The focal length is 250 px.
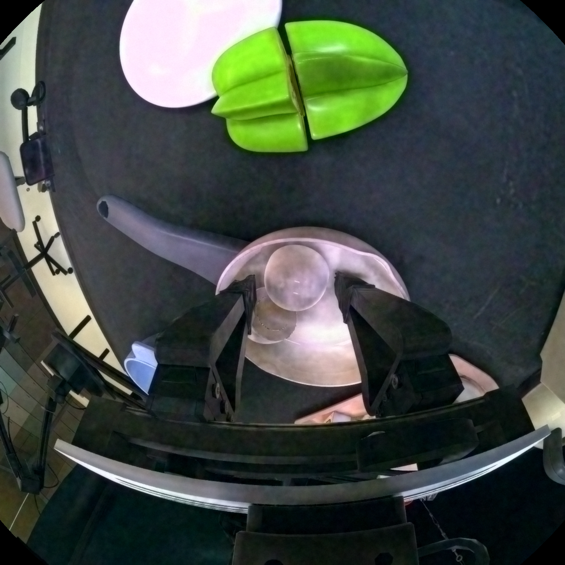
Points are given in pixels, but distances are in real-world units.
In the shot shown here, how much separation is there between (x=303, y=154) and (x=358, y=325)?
8.9cm

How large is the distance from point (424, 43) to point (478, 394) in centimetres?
24.4

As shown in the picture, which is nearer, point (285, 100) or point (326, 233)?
point (285, 100)

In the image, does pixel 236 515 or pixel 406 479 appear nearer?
pixel 406 479

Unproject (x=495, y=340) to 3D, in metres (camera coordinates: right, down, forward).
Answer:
(0.166, 0.045, 0.145)

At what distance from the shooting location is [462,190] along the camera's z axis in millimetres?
101

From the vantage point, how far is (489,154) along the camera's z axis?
0.09 m

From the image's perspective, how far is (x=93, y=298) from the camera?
0.888 feet

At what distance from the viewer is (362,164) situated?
11.1cm

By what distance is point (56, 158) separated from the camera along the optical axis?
153mm

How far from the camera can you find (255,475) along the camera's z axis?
0.07 meters

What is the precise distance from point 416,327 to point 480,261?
9.0 centimetres

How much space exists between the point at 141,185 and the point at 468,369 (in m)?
0.28

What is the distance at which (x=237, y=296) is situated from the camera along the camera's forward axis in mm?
111

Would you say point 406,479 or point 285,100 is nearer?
point 406,479

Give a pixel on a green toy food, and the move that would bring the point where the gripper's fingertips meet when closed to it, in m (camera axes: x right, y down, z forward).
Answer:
(324, 60), offset (0.004, -0.062, -0.095)

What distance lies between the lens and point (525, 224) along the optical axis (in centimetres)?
9.5

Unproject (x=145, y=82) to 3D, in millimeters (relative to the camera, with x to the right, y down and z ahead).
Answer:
(-77, -113, 97)
